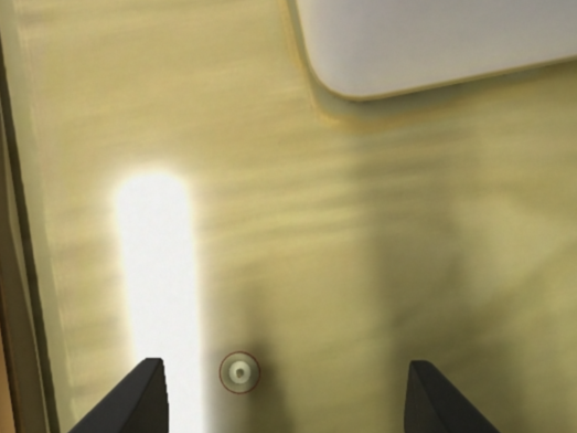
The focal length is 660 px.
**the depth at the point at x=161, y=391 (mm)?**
About 104mm.

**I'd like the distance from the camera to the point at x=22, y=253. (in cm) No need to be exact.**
About 18cm.

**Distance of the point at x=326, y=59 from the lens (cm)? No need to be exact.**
About 16cm.

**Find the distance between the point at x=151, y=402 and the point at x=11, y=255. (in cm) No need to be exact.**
About 9cm.

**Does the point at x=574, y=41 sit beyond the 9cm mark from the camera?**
Yes.

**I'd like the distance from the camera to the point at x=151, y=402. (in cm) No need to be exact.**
About 10cm.

